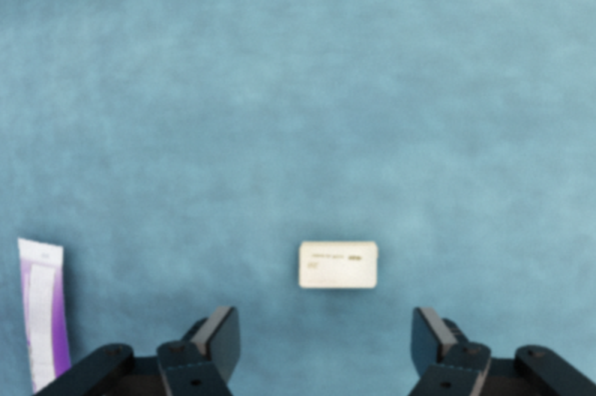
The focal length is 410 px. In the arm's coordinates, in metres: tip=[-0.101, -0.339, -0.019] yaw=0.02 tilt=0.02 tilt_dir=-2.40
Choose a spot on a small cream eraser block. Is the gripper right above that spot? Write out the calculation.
Small cream eraser block: at (350, 267)
Spot straight below the gripper: (329, 276)
Offset right in the image ≈ 0.012 m
Offset up in the image ≈ 0.006 m
Image right, in the arm's axes = (cos(yaw), sin(yaw)) = (cos(0.02), sin(0.02)) = (1.000, 0.020)
Image up, in the arm's axes = (-sin(yaw), cos(yaw)) = (-0.020, 1.000)
Move = offset right · image right + offset up · image up = 0.012 · (1.000, 0.020) + 0.006 · (-0.020, 1.000) = (0.012, 0.006) m
Target = tip + move = (-0.101, -0.339) + (0.012, 0.006) = (-0.089, -0.333) m
Distance to move = √(0.012² + 0.006²) = 0.013 m
Lined up (within 0.02 m)? 0.013 < 0.02, so yes
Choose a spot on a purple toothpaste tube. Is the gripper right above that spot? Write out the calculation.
Purple toothpaste tube: at (48, 293)
Spot straight below the gripper: (329, 276)
Offset right in the image ≈ -0.191 m
Offset up in the image ≈ -0.017 m
Image right, in the arm's axes = (cos(yaw), sin(yaw)) = (cos(0.02), sin(0.02)) = (1.000, 0.020)
Image up, in the arm's axes = (-sin(yaw), cos(yaw)) = (-0.020, 1.000)
Move = offset right · image right + offset up · image up = -0.191 · (1.000, 0.020) + (-0.017) · (-0.020, 1.000) = (-0.191, -0.021) m
Target = tip + move = (-0.101, -0.339) + (-0.191, -0.021) = (-0.292, -0.360) m
Distance to move = √((-0.191)² + (-0.021)²) = 0.192 m
Lined up (within 0.02 m)? 0.192 ≥ 0.02, so no
